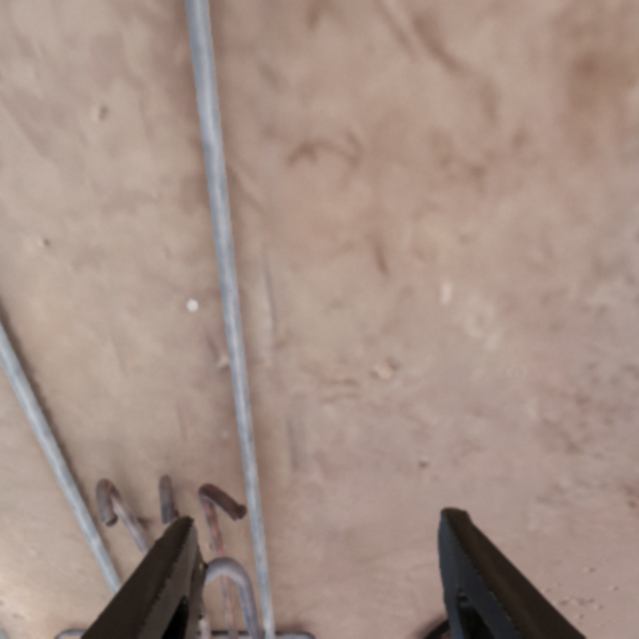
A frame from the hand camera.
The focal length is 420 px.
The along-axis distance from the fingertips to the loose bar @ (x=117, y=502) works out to 5.4 inches.
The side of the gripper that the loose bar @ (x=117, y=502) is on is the left.
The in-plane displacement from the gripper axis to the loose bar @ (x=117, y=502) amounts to 5.0 inches left and 6.3 inches down.
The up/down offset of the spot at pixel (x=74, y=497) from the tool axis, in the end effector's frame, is 6.5 inches down.
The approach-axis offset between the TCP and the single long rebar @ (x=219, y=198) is 5.1 inches.
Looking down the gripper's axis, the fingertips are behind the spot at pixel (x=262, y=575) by 5.2 inches.
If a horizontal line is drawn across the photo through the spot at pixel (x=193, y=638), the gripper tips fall above it.
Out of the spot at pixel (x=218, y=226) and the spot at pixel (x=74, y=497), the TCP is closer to the spot at pixel (x=218, y=226).
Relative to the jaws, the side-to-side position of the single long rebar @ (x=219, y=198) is 1.5 inches left.
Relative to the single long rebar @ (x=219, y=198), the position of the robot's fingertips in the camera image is lower.
